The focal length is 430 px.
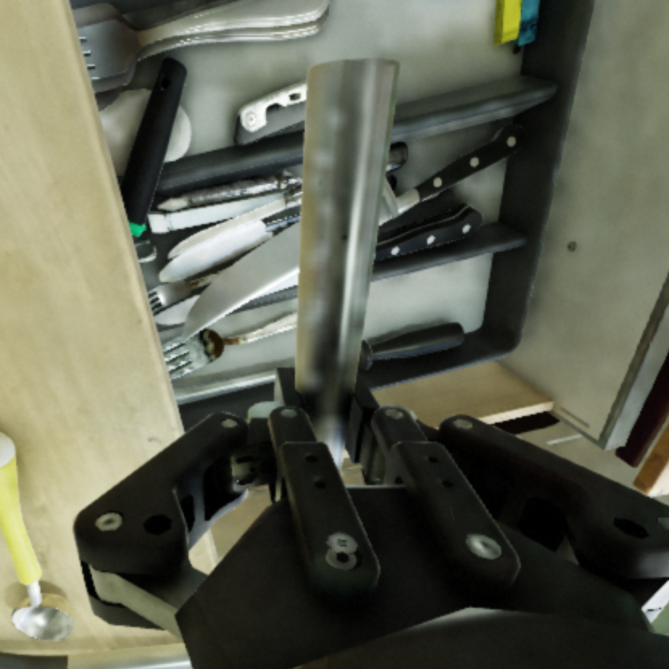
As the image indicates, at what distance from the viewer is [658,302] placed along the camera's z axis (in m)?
0.39

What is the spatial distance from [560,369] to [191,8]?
0.43 m

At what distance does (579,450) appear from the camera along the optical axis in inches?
48.09

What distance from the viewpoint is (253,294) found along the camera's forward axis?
0.38 m

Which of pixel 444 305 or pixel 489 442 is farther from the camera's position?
pixel 444 305

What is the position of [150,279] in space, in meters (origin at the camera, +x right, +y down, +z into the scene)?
(-0.168, -0.043, 0.367)

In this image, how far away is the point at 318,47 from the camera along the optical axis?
1.210 ft

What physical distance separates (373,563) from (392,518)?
22 mm

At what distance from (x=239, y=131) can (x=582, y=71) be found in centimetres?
26.8

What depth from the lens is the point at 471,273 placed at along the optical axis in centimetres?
49.6

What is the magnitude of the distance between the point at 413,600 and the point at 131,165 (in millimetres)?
342

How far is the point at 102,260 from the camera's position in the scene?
18.6 cm

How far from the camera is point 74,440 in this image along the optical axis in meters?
0.21

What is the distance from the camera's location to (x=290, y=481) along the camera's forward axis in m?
0.09

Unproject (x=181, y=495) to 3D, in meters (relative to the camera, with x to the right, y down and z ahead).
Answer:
(-0.037, 0.040, 0.090)

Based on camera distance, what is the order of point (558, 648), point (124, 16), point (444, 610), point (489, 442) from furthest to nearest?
point (124, 16), point (489, 442), point (444, 610), point (558, 648)

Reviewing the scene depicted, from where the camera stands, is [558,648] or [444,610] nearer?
[558,648]
